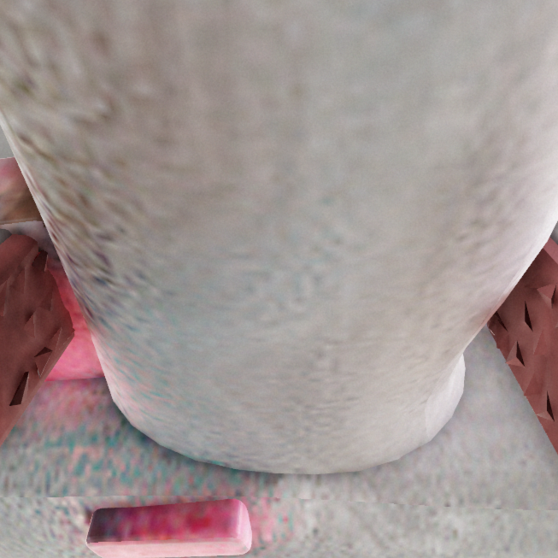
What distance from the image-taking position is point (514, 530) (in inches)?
2.93

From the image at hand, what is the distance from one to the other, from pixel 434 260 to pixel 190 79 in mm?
23

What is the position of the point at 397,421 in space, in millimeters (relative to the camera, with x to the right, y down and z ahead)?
(14, 17, 68)

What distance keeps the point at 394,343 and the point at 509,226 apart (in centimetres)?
1.6

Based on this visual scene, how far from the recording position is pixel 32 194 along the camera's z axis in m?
0.05

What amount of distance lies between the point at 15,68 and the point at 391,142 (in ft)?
0.07

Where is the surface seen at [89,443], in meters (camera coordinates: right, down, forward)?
(-0.025, 0.021, 0.076)

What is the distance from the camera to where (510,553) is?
7.6cm

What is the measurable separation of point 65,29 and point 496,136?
0.03 meters

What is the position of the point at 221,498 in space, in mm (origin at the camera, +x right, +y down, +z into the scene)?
(-7, 28, 73)

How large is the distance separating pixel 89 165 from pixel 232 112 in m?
0.01

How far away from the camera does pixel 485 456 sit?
0.07 metres

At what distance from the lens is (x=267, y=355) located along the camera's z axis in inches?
2.05

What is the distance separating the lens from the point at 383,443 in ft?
0.23

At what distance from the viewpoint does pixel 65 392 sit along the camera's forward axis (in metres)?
0.08

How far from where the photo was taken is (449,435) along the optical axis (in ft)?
0.25

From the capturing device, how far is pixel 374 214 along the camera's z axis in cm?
3.6
